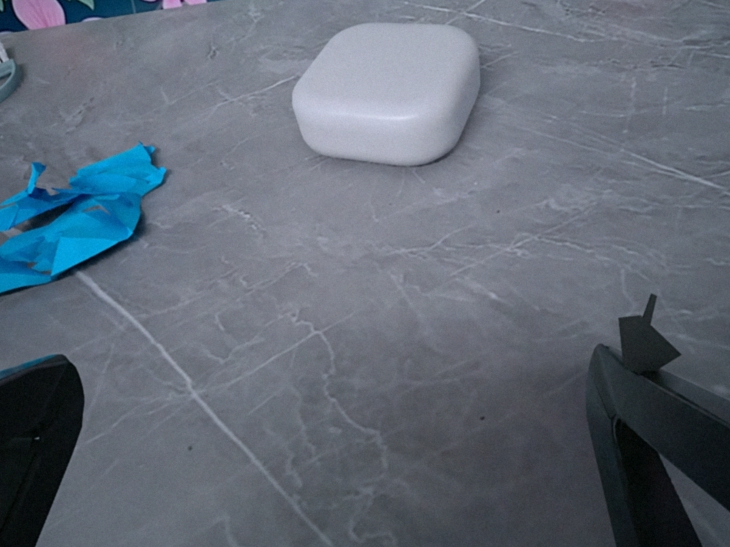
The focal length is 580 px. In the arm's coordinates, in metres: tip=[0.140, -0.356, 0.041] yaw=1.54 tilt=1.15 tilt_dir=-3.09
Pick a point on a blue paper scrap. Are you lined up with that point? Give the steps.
Blue paper scrap: at (2, 265)
Going straight down, the gripper lands at: (391, 528)
Offset right in the image ≈ -0.174 m
Offset up in the image ≈ 0.115 m
Image right, in the arm's axes = (cos(yaw), sin(yaw)) = (cos(1.54), sin(1.54)) = (0.031, 1.000)
Image up, in the arm's axes = (-sin(yaw), cos(yaw)) = (-1.000, 0.031)
Move = offset right · image right + offset up · image up = -0.174 · (0.031, 1.000) + 0.115 · (-1.000, 0.031) = (-0.120, -0.170) m
Goal = tip + move = (0.140, -0.356) + (-0.120, -0.170) = (0.020, -0.526) m
Length of the move = √((-0.120)² + (-0.170)²) = 0.208 m
Lined up (within 0.02 m)? 0.208 ≥ 0.02, so no
